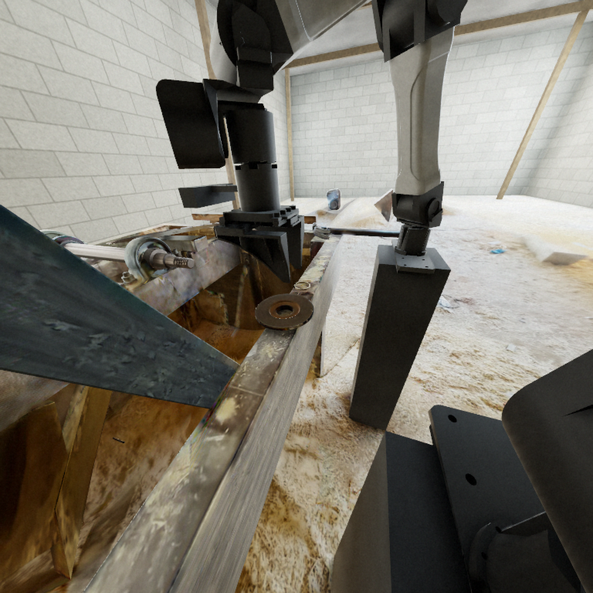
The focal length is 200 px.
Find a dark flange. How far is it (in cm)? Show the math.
Position in the image: (289, 303)
Edges: (254, 311), (313, 311)
Apparent size = 313 - 254 = 59 px
Real size ≈ 8.4 cm
Distance = focal length * real size / apparent size = 200 * 8.4 / 59 = 28.5 cm
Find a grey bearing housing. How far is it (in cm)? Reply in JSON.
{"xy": [136, 252], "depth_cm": 43.0}
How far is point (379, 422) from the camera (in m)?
0.759
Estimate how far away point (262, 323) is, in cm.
26.9
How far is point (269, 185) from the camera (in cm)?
25.9
